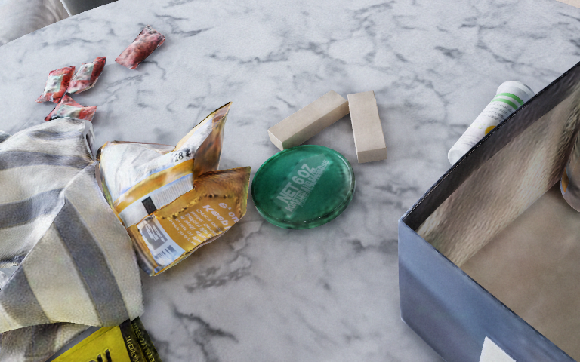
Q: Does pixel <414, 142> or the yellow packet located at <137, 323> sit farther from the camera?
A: Pixel <414, 142>.
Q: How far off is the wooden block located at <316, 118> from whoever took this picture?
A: Roughly 0.447 metres.
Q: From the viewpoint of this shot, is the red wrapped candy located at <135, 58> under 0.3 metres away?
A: No.
